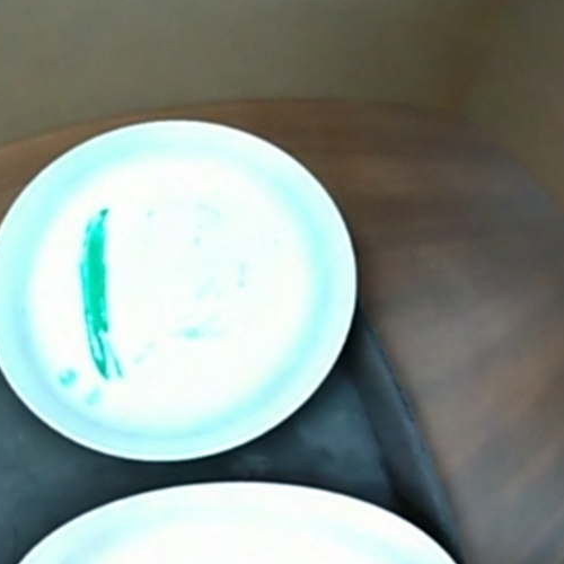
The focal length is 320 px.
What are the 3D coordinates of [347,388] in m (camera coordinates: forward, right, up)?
(0.147, 0.033, -0.051)

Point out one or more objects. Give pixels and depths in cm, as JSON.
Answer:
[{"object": "white plate", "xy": [120, 244], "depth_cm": 14.9}]

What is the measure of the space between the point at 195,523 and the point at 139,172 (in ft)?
0.622

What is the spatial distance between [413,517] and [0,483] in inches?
7.43

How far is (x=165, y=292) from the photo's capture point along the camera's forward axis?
0.470ft

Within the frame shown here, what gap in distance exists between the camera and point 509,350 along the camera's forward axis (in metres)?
0.181

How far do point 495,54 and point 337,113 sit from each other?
1.169ft

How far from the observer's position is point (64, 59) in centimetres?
20.0

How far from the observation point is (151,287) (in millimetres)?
143

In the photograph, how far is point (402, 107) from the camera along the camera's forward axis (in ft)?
1.346

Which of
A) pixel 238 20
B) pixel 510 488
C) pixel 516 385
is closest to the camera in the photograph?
pixel 510 488

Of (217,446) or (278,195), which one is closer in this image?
(217,446)

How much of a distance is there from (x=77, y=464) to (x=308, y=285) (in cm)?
14.1

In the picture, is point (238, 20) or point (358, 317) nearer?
point (358, 317)

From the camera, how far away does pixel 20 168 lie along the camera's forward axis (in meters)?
0.206

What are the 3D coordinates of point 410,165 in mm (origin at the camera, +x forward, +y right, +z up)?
(296, 135, 118)

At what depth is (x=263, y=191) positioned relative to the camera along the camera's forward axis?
18.5 cm

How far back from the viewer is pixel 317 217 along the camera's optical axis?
174mm
